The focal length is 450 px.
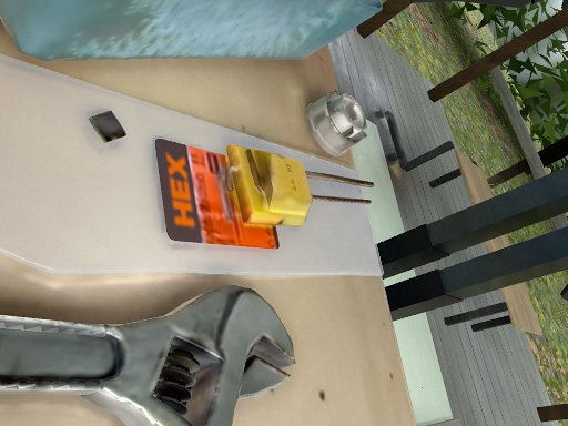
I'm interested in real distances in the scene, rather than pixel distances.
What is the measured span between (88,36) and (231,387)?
161 millimetres

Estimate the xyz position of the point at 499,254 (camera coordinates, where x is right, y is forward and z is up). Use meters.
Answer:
(0.368, 0.770, -0.071)

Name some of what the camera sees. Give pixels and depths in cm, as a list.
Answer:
- yellow block (280,202): 26.7 cm
- silver adjustable wrench (124,368): 16.1 cm
- grey finned cylinder (341,131): 36.3 cm

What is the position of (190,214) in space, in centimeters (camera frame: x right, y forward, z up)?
(-4.7, 22.8, -0.1)

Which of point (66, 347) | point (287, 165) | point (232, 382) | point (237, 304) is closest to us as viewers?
point (66, 347)

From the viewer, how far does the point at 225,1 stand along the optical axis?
0.742 ft

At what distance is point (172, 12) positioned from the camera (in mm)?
210

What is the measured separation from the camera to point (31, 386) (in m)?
0.14

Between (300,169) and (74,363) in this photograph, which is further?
(300,169)

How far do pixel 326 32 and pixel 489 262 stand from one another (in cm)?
58.1

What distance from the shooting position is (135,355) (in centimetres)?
16.5

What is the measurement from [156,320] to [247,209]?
9.3cm

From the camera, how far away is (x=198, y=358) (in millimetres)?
191

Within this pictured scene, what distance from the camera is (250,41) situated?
29.8cm

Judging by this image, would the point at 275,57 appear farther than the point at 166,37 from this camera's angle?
Yes

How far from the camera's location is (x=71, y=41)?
193 millimetres

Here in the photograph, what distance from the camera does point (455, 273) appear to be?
81.5cm

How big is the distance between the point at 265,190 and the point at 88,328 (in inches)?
5.27
